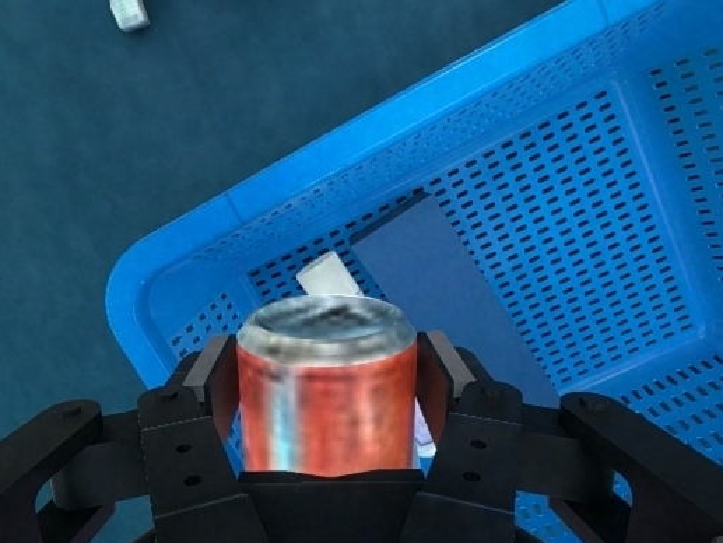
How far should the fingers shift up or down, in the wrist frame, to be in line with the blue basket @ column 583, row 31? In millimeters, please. up by 107
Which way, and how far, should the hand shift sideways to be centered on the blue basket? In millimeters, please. right by 105
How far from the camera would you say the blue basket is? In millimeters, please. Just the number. 213
